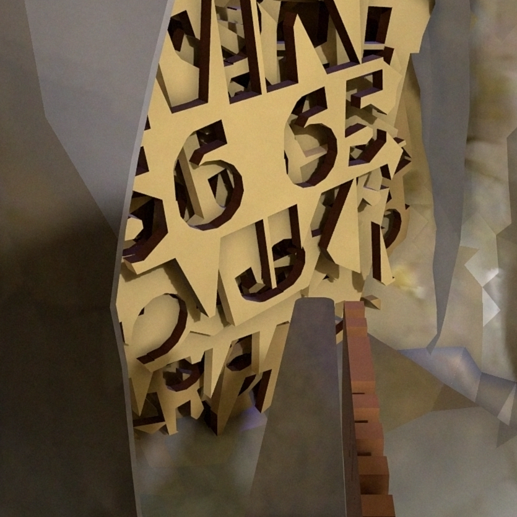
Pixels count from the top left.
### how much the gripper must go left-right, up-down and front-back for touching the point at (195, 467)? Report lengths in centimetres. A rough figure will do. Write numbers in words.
left five centimetres, down eight centimetres, forward eight centimetres

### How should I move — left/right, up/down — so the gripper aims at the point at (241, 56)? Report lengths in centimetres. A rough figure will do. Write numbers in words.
left three centimetres, up three centimetres

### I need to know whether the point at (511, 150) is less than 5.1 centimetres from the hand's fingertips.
nope

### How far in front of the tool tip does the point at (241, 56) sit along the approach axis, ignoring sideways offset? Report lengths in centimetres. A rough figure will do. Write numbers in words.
seven centimetres

